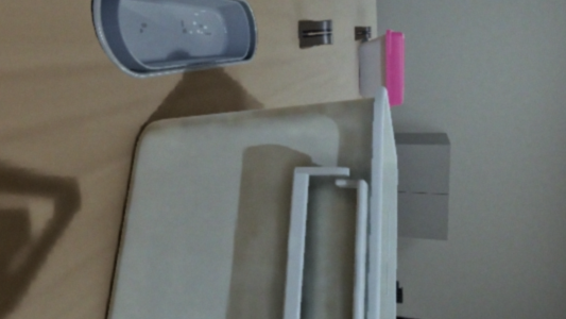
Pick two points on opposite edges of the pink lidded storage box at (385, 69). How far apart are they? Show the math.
Actual size ≈ 14.0 cm
Edges: (358, 69), (403, 69)
Size in the image = 403 - 358 = 45 px
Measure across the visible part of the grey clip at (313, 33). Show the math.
Actual size ≈ 5.0 cm
Edges: (298, 34), (332, 33)
Size in the image = sqrt((332 - 298)^2 + (34 - 33)^2) = 34 px
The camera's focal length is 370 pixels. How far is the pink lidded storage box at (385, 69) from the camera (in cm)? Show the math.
Depth = focal length * actual size / size in the image = 370 * 14.0 / 45 = 115.1 cm
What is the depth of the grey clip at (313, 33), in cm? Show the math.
Depth = focal length * actual size / size in the image = 370 * 5.0 / 34 = 54.4 cm
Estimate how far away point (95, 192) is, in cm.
19.7
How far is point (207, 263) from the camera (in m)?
0.186
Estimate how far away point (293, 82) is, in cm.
53.6
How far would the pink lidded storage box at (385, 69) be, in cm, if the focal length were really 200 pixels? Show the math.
Depth = focal length * actual size / size in the image = 200 * 14.0 / 45 = 62.2 cm
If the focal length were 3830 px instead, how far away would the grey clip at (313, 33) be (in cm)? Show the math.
Depth = focal length * actual size / size in the image = 3830 * 5.0 / 34 = 563.2 cm
